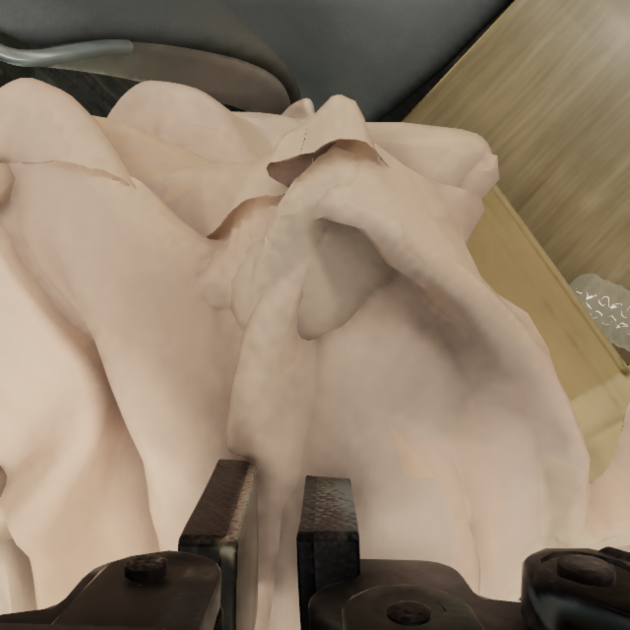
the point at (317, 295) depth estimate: 87 millimeters.
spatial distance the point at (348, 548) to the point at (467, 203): 50 millimeters.
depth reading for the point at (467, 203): 88 millimeters.
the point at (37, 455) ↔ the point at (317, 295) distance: 71 millimeters.
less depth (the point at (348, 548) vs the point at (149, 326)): The point at (348, 548).
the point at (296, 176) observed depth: 88 millimeters.
